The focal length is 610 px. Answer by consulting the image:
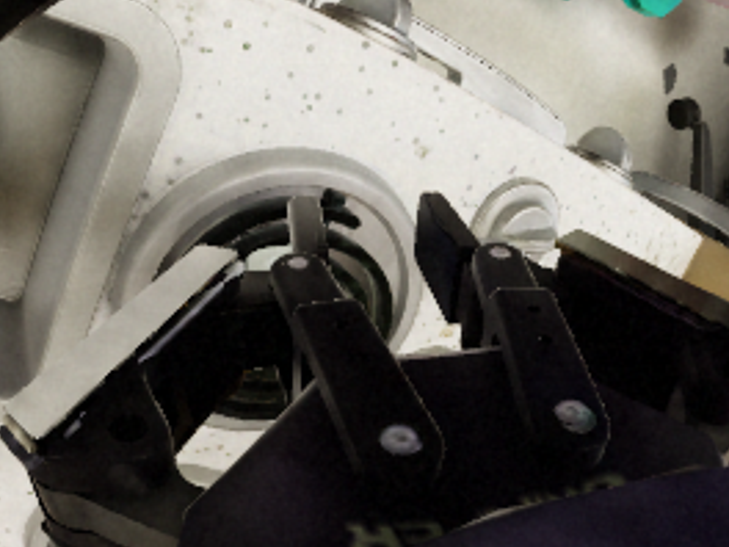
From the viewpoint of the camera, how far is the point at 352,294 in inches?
9.78

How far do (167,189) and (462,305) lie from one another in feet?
0.403

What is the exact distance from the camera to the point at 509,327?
0.336 ft

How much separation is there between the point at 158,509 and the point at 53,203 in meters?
0.219

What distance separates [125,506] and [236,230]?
0.469 feet

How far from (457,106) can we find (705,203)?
29.0cm

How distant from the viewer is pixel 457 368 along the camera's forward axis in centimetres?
10.2

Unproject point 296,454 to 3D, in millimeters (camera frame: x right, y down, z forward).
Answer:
(-9, 26, 83)

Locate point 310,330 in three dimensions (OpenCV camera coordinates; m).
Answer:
(-0.009, 0.009, 0.099)

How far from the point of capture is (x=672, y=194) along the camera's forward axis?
452mm

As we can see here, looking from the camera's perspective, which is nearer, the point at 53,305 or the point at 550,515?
the point at 550,515

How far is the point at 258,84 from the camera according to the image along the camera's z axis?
20.8cm

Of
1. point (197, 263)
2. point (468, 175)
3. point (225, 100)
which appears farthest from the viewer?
point (468, 175)

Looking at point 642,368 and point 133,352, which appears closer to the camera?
point 133,352

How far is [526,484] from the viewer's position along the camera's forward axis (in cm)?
7.9

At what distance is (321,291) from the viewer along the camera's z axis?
117 millimetres

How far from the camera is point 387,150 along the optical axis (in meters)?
0.243
